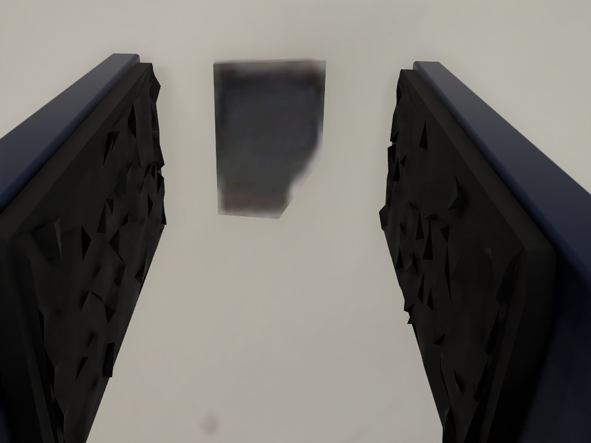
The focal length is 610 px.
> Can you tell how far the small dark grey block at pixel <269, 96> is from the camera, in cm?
8.9cm from the camera.
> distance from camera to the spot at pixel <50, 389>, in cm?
4.7cm.
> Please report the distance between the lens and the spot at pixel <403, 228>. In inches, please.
Roughly 3.1in from the viewpoint.
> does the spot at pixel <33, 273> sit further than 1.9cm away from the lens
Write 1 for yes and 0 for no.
1
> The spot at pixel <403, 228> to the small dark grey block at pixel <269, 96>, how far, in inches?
Around 1.1in.
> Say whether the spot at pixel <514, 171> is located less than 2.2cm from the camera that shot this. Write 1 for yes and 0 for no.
0
